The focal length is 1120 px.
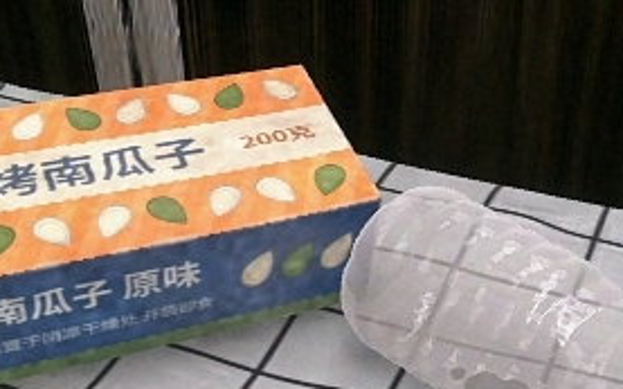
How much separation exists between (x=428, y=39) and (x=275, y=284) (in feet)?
1.714

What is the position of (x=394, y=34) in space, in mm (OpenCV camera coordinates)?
(64, -122, 868)

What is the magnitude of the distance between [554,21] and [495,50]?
56mm

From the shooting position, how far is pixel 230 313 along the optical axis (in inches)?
15.63

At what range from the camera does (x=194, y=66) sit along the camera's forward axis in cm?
82.4

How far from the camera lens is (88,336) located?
384mm

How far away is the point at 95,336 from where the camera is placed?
385mm

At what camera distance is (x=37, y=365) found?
1.261ft

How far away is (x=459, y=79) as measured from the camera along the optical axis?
3.010ft

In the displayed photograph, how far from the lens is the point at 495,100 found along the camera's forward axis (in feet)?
3.102

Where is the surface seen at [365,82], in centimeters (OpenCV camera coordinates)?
(4.3, -8.8, 88.4)

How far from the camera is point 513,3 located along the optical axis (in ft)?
2.934

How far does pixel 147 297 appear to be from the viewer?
1.251 feet

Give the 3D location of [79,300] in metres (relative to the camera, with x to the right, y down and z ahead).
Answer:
(-0.075, 0.035, 0.374)

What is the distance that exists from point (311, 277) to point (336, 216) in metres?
0.028
